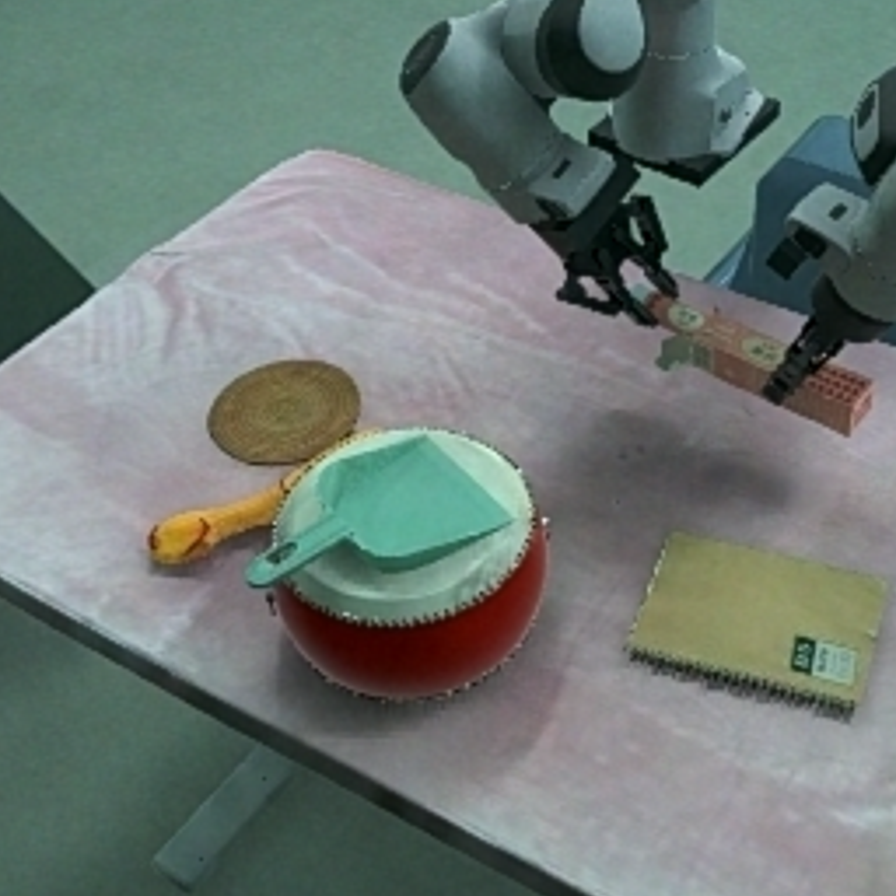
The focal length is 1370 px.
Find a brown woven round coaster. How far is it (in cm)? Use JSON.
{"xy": [243, 421], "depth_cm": 137.9}
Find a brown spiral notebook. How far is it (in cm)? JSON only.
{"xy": [750, 631], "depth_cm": 116.7}
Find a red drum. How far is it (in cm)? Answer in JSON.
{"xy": [442, 628], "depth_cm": 106.2}
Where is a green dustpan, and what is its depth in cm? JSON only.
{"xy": [432, 502], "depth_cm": 112.6}
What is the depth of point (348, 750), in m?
1.096
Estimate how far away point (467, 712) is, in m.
1.123
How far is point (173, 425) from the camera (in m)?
1.384
